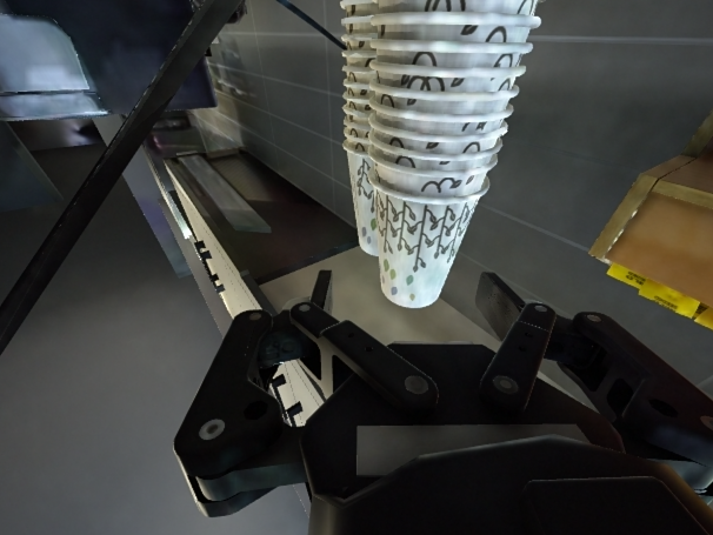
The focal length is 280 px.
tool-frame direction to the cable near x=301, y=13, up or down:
up
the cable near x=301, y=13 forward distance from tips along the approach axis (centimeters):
26
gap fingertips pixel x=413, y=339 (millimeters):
390
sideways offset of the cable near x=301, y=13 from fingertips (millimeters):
88 to the left
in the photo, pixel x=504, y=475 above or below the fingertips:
below
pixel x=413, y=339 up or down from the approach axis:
down
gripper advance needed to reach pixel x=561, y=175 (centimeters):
22
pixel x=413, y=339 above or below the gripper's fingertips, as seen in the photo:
below
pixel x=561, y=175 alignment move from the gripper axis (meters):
0.23 to the right, 0.04 up
